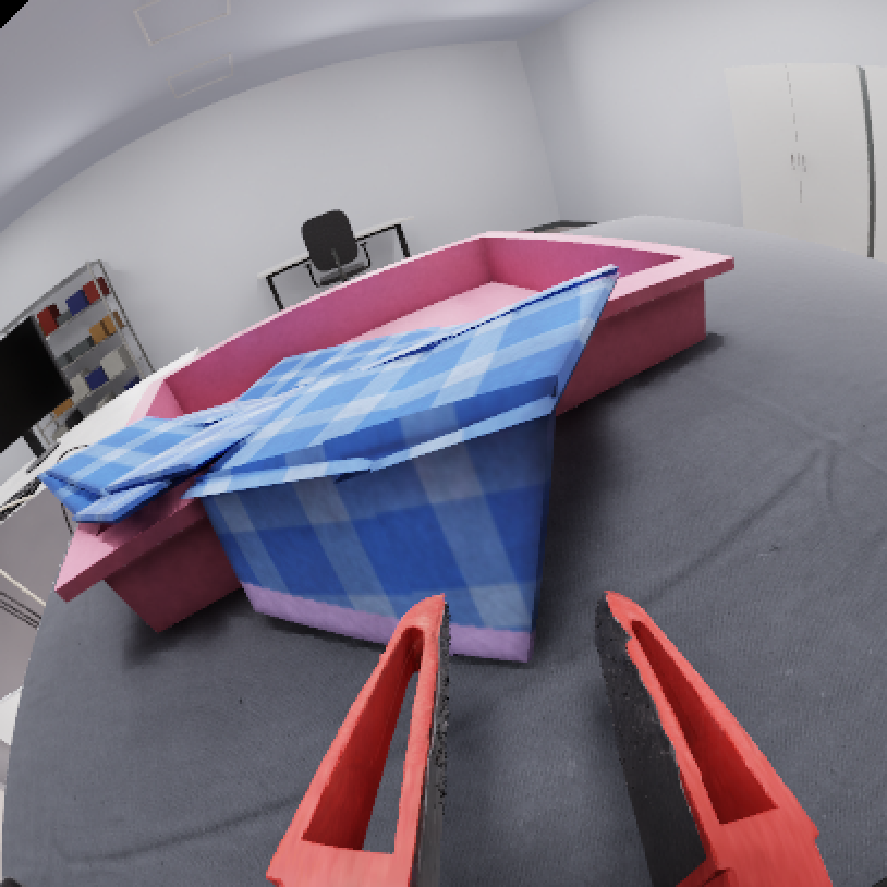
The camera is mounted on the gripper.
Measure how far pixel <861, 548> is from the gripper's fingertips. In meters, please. 0.130 meters
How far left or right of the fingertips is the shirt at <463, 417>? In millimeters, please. left by 14 millimeters
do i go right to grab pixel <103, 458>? no
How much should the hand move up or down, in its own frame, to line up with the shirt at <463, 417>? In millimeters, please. up by 41 millimeters
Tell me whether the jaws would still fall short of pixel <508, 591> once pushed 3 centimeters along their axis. no
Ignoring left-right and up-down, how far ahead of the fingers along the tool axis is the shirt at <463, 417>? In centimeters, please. 1.5 centimeters
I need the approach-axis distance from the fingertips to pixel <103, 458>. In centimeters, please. 9.0 centimeters
